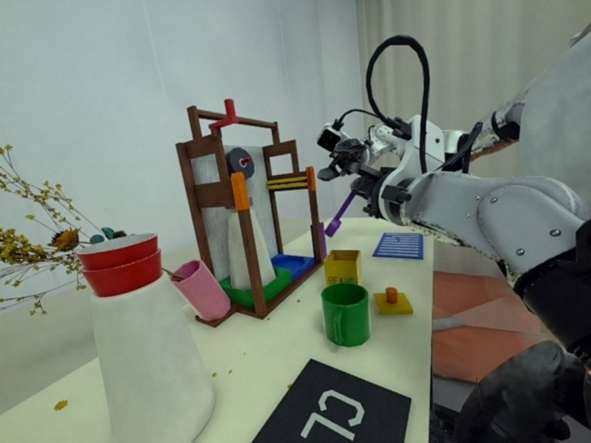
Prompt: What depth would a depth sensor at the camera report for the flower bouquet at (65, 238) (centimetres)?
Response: It's roughly 25.2 cm from the lens.

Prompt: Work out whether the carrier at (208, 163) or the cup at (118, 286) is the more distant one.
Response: Farther: the carrier

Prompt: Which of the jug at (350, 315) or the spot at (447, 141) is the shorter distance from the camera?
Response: The jug at (350, 315), I think.

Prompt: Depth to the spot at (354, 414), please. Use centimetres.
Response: I'd say 19.8 cm.

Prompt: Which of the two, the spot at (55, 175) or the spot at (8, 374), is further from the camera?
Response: The spot at (55, 175), by depth.

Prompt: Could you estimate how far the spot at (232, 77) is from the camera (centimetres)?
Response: Roughly 105.1 cm.

